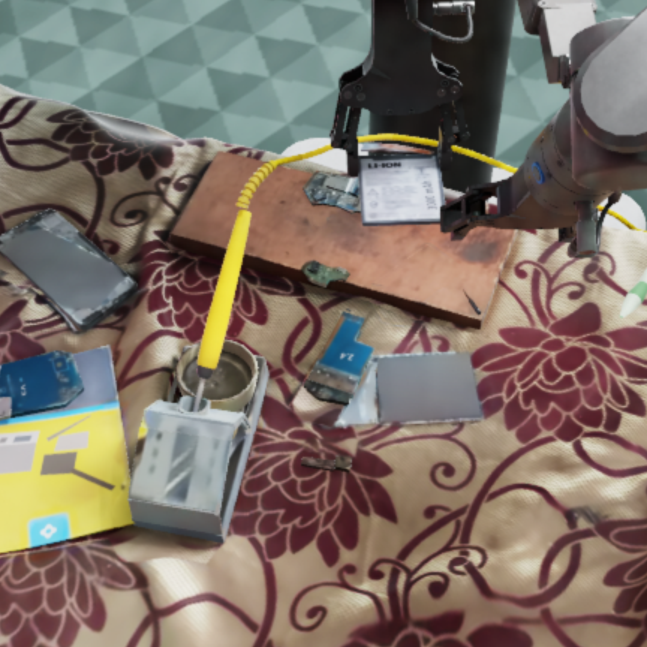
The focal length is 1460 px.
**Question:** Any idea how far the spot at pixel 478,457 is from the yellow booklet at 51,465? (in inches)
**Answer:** approx. 13.4 in

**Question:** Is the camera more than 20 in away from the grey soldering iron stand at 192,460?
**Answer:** yes

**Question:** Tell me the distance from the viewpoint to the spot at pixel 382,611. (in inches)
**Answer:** approx. 41.4 in

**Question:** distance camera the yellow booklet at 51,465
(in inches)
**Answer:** approx. 45.2 in

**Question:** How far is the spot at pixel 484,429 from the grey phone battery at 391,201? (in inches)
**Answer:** approx. 7.9 in

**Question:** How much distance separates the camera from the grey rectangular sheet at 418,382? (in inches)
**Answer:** approx. 47.5 in

